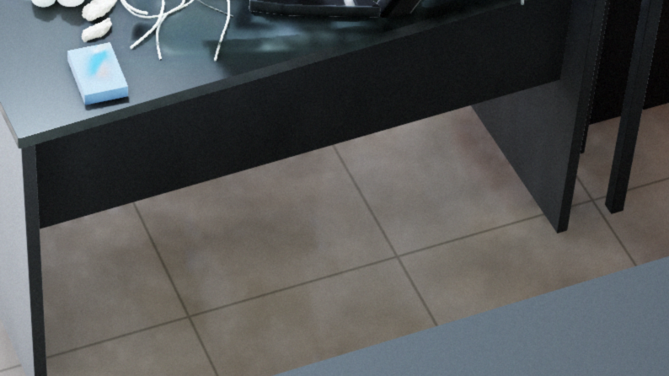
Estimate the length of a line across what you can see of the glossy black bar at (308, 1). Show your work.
Physical size ≈ 22.7 cm
Opposite edges: (249, 0), (377, 4)
Size in pixels = √((377 - 249)² + (4 - 0)²) = 128 px
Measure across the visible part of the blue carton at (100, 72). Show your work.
Physical size ≈ 8.0 cm
Opposite edges: (75, 82), (119, 65)
Size in pixels = √((119 - 75)² + (82 - 65)²) = 47 px
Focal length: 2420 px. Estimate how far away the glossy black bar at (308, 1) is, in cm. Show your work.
Distance = focal length · physical size / size in pixels = 2420 · 22.7 / 128 = 429.2 cm
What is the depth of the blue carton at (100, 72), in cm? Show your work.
Distance = focal length · physical size / size in pixels = 2420 · 8.0 / 47 = 411.9 cm
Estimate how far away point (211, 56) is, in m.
4.216
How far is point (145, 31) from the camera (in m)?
4.250
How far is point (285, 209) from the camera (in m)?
4.995
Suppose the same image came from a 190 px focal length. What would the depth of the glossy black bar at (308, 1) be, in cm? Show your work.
Distance = focal length · physical size / size in pixels = 190 · 22.7 / 128 = 33.7 cm
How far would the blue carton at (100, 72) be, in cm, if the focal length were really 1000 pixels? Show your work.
Distance = focal length · physical size / size in pixels = 1000 · 8.0 / 47 = 170.2 cm
